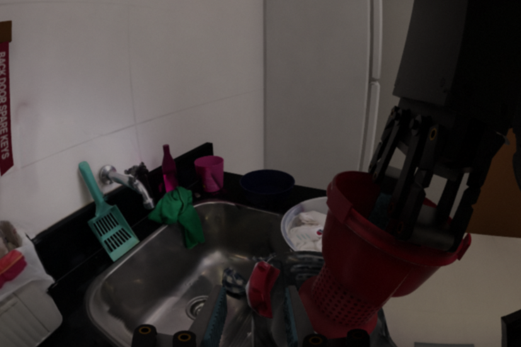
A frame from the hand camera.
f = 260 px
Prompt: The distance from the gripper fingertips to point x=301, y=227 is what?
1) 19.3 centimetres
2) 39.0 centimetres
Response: 2)

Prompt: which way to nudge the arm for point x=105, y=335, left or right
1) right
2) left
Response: 2)

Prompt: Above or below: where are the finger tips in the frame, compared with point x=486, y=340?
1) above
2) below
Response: 1)

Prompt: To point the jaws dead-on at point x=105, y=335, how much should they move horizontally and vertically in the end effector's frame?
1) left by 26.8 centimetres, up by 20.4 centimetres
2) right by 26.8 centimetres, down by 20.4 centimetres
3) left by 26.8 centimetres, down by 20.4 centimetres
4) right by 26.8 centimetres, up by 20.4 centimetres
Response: 3)

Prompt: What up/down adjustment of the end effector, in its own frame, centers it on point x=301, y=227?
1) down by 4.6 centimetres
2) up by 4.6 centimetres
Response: 1)

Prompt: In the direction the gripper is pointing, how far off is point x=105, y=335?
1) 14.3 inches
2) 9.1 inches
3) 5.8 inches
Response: 3)

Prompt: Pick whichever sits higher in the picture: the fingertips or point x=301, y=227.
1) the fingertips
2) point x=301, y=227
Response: 2)

